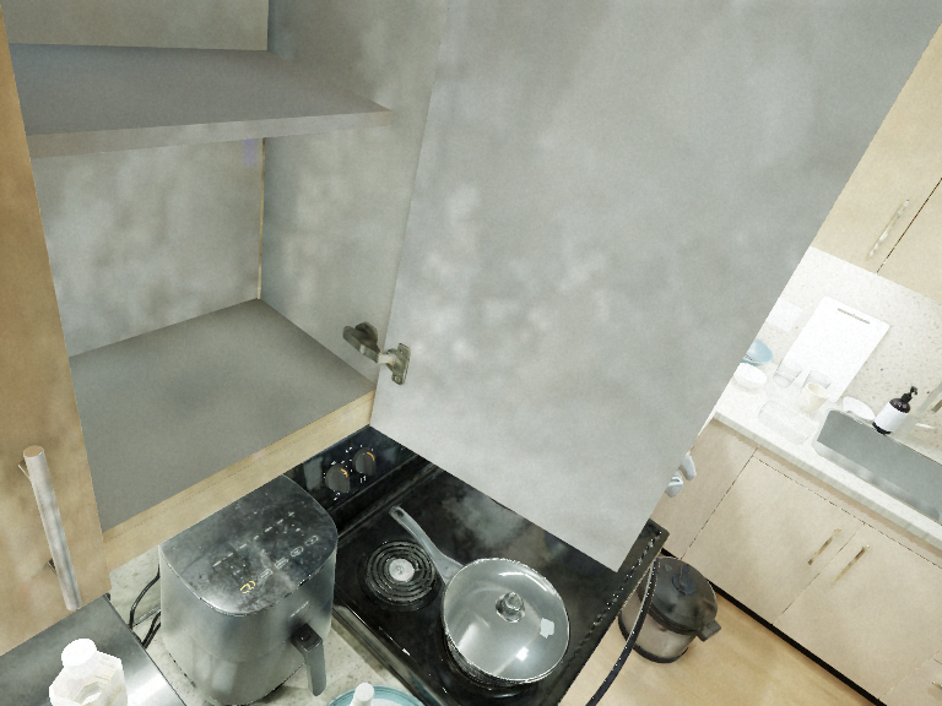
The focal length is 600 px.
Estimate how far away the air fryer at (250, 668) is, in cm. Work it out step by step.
Actual size ~ 24.0 cm
Endpoints: (198, 687), (323, 643)
Size in the image = sqrt((323 - 198)**2 + (687 - 643)**2) = 133 px
Depth = focal length * actual size / size in the image = 600 * 24.0 / 133 = 108.3 cm
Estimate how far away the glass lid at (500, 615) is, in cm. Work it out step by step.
Actual size ~ 26.5 cm
Endpoints: (456, 571), (554, 670)
Size in the image = sqrt((554 - 456)**2 + (670 - 571)**2) = 139 px
Depth = focal length * actual size / size in the image = 600 * 26.5 / 139 = 114.4 cm
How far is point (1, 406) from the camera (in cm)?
43.1
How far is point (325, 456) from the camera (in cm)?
117.7
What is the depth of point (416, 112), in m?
0.666
